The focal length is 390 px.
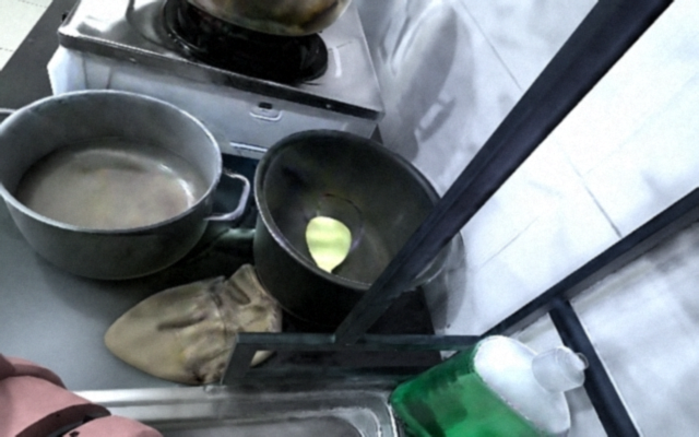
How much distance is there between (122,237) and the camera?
37.4cm

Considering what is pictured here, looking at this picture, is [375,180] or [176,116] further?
[375,180]

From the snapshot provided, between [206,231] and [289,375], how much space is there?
0.23m

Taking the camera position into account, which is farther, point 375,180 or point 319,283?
point 375,180

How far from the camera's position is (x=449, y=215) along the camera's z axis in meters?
0.22

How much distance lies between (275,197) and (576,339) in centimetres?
38.0

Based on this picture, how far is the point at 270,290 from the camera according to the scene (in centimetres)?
46.8

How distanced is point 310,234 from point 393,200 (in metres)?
0.13

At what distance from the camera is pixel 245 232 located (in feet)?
1.80

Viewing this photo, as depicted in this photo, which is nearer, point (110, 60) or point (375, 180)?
point (110, 60)

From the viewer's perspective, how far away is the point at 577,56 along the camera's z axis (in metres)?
0.15

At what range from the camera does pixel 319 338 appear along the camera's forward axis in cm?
35.6

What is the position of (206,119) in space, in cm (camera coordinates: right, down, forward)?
(-19.4, -13.5, 53.1)

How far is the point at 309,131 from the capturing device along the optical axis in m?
0.50

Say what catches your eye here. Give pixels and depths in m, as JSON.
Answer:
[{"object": "pale yellow-green utensil", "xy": [331, 251], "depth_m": 0.568}, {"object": "beige-brown cloth", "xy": [193, 328], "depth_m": 0.432}, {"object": "grey metal pot", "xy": [150, 156], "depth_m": 0.515}]

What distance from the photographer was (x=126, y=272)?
0.42 m

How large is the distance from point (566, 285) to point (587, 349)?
5.5 centimetres

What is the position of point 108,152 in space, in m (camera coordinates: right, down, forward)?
(-0.307, -0.084, 0.496)
